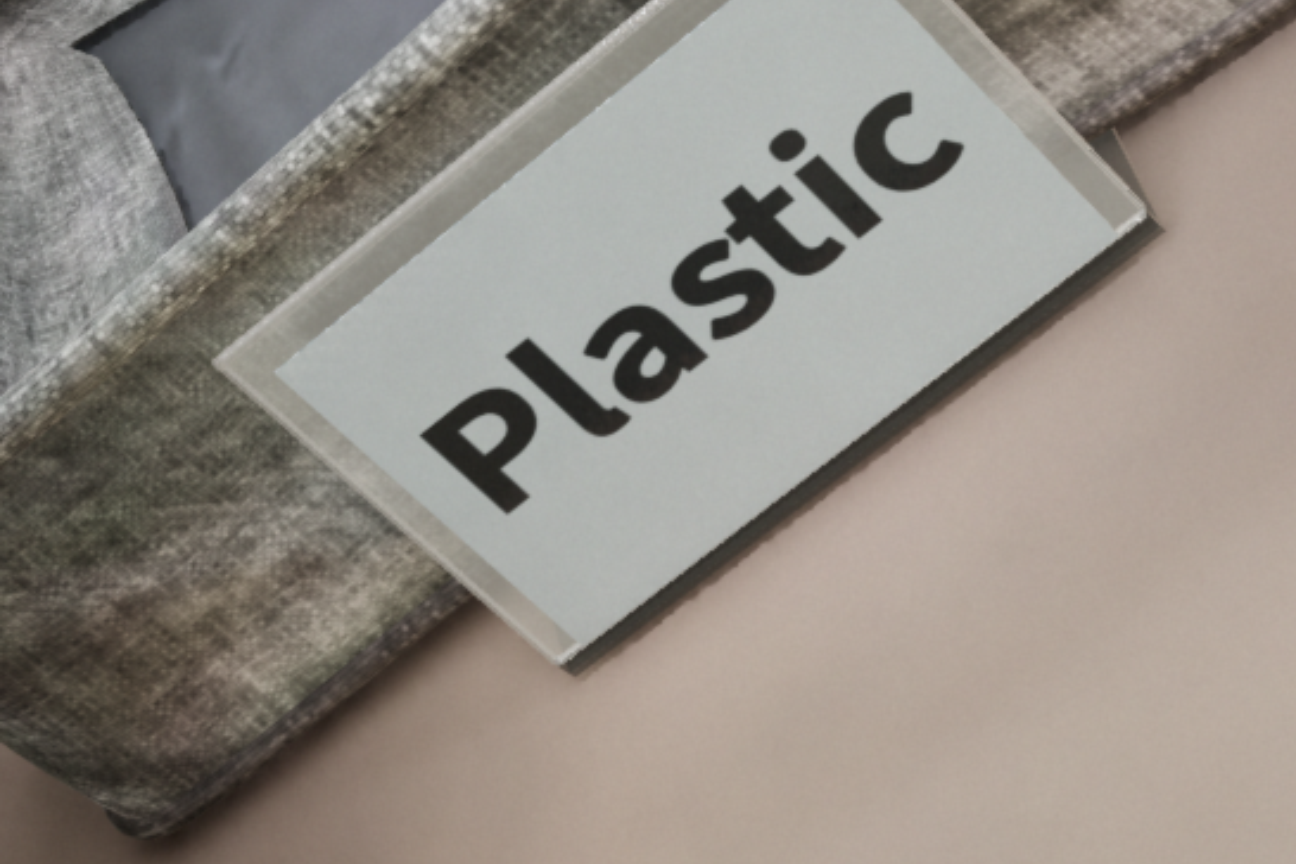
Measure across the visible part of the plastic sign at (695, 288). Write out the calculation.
Physical size: about 12.4 cm
Endpoints: (401, 530), (994, 44)
Apparent size = sqrt((994 - 401)^2 + (530 - 44)^2) = 767 px
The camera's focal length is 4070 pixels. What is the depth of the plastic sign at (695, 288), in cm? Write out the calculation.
Distance from the camera = focal length * physical size / apparent size = 4070 * 12.4 / 767 = 65.8 cm
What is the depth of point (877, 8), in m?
0.609
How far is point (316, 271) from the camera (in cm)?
62.9
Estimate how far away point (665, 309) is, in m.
0.634
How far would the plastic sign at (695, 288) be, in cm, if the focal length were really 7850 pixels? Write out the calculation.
Distance from the camera = focal length * physical size / apparent size = 7850 * 12.4 / 767 = 126.9 cm
